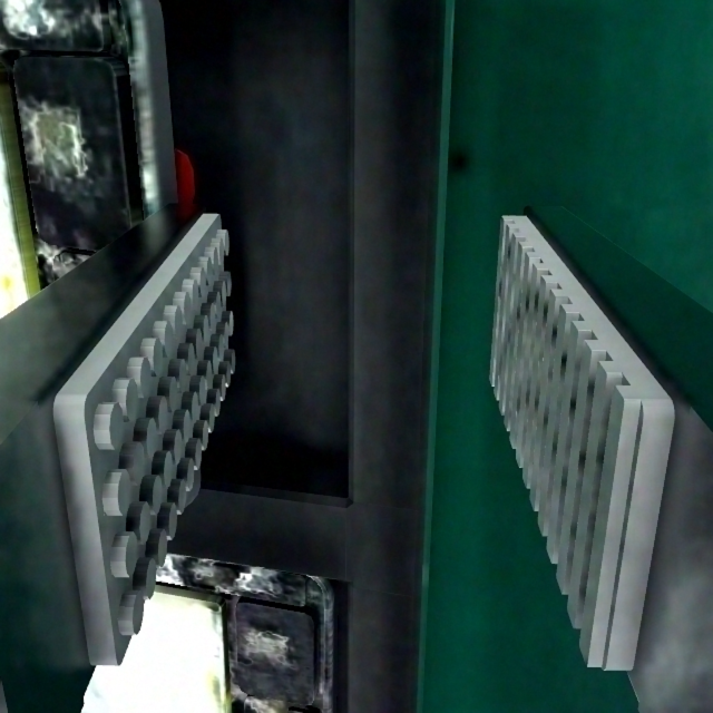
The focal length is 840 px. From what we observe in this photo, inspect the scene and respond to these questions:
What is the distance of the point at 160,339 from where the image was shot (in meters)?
0.069

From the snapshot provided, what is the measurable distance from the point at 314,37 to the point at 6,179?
0.051 m

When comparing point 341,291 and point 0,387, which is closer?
point 0,387

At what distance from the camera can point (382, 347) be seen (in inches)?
5.13

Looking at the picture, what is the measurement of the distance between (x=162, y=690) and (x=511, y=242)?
134 millimetres

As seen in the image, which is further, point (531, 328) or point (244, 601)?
point (244, 601)

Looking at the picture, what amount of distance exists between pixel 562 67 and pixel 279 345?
67mm

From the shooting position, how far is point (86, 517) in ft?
0.182

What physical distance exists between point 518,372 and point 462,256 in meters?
0.067

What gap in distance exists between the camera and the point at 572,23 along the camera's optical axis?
0.135 m

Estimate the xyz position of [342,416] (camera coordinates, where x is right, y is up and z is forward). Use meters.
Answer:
(-0.003, -0.011, 0.153)

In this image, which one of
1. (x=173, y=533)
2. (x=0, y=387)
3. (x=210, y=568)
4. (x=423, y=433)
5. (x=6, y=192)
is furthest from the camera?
(x=210, y=568)

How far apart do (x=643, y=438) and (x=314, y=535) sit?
0.331ft

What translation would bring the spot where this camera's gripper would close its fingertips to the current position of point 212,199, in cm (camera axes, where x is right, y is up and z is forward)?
(-2.5, 2.0, 3.9)

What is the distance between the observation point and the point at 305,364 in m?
0.151

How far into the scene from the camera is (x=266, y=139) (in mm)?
137

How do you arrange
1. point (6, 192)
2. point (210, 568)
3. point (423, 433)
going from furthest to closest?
point (210, 568) → point (423, 433) → point (6, 192)

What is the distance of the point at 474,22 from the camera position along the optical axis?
0.137m

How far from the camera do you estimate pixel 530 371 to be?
3.29 inches

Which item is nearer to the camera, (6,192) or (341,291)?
(6,192)

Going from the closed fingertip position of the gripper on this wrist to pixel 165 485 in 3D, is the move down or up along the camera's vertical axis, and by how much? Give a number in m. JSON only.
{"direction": "down", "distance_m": 0.018}

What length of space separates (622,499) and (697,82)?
10.3 centimetres

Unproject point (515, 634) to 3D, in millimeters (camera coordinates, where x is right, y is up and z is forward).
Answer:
(35, -60, 182)

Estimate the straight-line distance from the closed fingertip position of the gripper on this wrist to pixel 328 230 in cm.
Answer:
3.9

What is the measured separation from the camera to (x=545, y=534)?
0.076 meters

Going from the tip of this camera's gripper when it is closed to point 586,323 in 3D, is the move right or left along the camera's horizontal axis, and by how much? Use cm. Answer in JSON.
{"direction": "right", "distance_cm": 1.7}

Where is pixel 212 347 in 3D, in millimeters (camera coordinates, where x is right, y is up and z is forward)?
(-16, 1, 93)
